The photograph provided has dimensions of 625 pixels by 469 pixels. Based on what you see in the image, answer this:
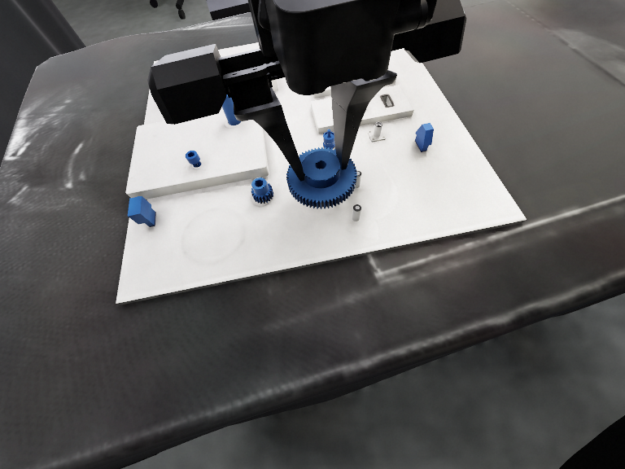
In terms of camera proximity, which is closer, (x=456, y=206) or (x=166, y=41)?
(x=456, y=206)

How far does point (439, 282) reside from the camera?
0.23 metres

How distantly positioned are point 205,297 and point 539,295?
0.29 m

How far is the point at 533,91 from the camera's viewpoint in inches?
13.24

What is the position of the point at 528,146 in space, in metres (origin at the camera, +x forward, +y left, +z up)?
(0.297, -0.241, 0.098)

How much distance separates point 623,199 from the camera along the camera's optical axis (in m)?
0.26

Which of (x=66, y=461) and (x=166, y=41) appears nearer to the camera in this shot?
(x=66, y=461)

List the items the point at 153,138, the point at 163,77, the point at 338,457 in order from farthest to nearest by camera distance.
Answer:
1. the point at 338,457
2. the point at 153,138
3. the point at 163,77

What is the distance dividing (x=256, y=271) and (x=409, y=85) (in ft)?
1.01

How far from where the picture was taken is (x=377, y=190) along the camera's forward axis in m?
0.28

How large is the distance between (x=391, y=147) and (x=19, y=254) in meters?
0.41

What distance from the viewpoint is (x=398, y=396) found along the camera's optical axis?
825 millimetres

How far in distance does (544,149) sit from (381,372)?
298 mm

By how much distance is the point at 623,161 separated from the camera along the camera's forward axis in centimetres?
27.9

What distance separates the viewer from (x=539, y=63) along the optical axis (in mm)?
360

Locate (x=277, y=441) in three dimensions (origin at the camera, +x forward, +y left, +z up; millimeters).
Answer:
(793, 103, -617)

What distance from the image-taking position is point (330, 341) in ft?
0.71

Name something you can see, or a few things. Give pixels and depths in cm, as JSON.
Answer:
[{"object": "small blue block", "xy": [426, 129], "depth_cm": 27.4}, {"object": "large blue gear", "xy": [331, 178], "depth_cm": 21.9}, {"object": "small blue gear", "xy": [260, 188], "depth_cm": 26.1}]
